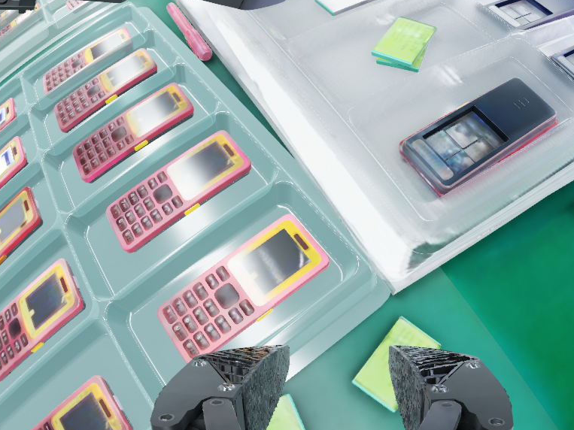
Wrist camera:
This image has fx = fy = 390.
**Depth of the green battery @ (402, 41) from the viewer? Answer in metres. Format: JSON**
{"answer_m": 0.286}

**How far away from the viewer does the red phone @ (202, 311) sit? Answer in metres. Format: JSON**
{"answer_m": 0.252}

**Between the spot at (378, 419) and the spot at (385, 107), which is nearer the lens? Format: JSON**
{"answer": "spot at (378, 419)"}

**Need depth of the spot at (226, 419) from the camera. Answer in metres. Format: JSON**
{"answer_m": 0.086}

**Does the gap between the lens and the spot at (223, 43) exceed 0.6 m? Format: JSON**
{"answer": false}

